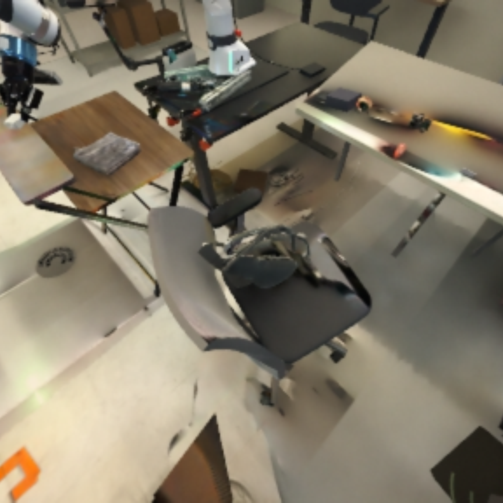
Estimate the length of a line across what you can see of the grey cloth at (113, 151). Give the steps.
Real span ~ 19.0 cm
Opposite edges: (85, 164), (136, 142)
Span in pixels = sqrt((136 - 85)**2 + (164 - 142)**2) = 56 px
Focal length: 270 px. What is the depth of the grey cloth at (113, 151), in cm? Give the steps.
Depth = focal length * real span / span in pixels = 270 * 19.0 / 56 = 91.6 cm
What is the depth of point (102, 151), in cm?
100.9
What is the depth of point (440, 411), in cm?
121.1
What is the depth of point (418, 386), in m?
1.263
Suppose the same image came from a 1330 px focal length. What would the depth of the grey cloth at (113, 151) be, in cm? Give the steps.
Depth = focal length * real span / span in pixels = 1330 * 19.0 / 56 = 451.2 cm
